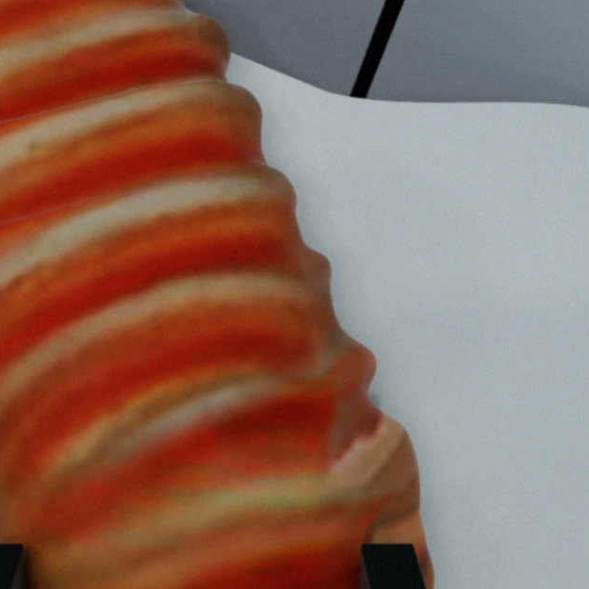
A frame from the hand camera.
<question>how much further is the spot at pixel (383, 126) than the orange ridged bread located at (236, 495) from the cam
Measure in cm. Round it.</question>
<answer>8 centimetres, approximately.</answer>
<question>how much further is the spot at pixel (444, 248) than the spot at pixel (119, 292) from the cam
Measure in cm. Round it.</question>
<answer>6 centimetres, approximately.</answer>
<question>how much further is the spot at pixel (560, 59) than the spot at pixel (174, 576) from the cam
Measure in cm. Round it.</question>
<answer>9 centimetres, approximately.</answer>
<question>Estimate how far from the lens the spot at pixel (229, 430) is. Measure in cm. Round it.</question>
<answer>15 centimetres.</answer>
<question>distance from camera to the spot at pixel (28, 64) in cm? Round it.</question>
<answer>It's 17 centimetres away.</answer>
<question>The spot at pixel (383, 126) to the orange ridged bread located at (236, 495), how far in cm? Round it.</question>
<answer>roughly 10 centimetres</answer>
